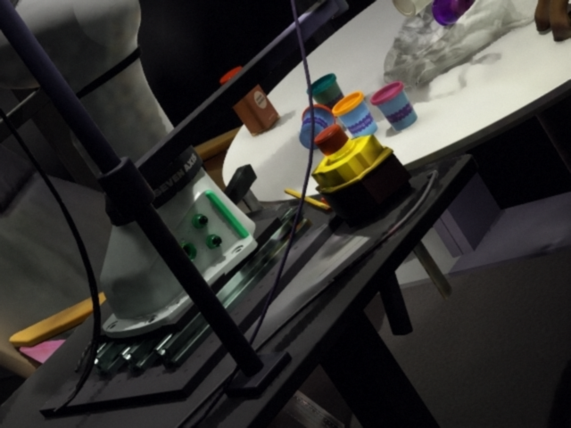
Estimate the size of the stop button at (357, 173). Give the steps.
Physical span ~ 11.8 cm
Opposite edges: (323, 131), (386, 208)
Apparent span = sqrt((386 - 323)**2 + (208 - 131)**2) = 99 px
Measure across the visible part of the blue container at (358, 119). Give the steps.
Physical span ~ 4.0 cm
Opposite edges: (348, 130), (371, 114)
Apparent span = sqrt((371 - 348)**2 + (130 - 114)**2) = 28 px
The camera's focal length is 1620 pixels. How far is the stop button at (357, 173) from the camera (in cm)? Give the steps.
Depth = focal length * physical span / apparent span = 1620 * 11.8 / 99 = 193.1 cm
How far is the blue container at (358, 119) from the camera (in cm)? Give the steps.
Depth = focal length * physical span / apparent span = 1620 * 4.0 / 28 = 231.4 cm
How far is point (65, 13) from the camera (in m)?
1.78
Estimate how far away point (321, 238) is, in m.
1.94
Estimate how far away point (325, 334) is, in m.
1.71
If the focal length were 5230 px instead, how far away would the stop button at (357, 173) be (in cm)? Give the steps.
Depth = focal length * physical span / apparent span = 5230 * 11.8 / 99 = 623.4 cm
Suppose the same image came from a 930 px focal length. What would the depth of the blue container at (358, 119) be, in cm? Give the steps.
Depth = focal length * physical span / apparent span = 930 * 4.0 / 28 = 132.9 cm
